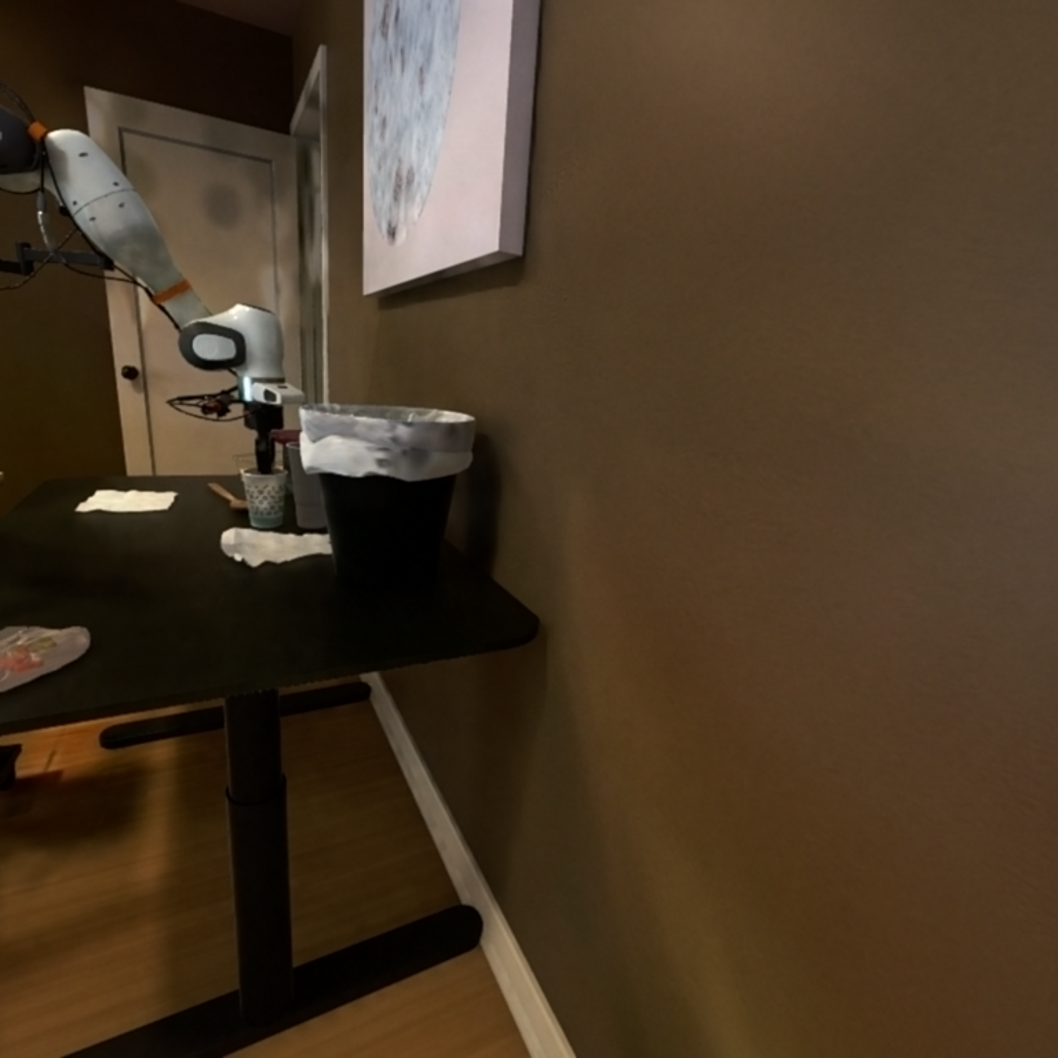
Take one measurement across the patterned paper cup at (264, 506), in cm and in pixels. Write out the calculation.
True size ~ 11.2 cm
Endpoints: (264, 475), (264, 527)
Size in the image = 527 - 475 = 52 px
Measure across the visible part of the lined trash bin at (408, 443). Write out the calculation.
True size ~ 26.1 cm
Endpoints: (300, 439), (472, 446)
Size in the image = sqrt((472 - 300)**2 + (446 - 439)**2) = 172 px
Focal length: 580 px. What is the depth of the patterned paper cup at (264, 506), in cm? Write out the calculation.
Distance = focal length * true size / size in the image = 580 * 11.2 / 52 = 124.9 cm
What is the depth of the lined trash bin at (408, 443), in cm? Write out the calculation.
Distance = focal length * true size / size in the image = 580 * 26.1 / 172 = 88.0 cm
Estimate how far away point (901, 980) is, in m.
0.427
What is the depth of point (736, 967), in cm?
57.0
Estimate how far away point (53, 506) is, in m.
1.241
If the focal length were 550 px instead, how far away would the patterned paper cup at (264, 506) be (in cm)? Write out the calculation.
Distance = focal length * true size / size in the image = 550 * 11.2 / 52 = 118.5 cm
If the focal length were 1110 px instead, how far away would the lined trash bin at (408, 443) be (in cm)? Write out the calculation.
Distance = focal length * true size / size in the image = 1110 * 26.1 / 172 = 168.4 cm
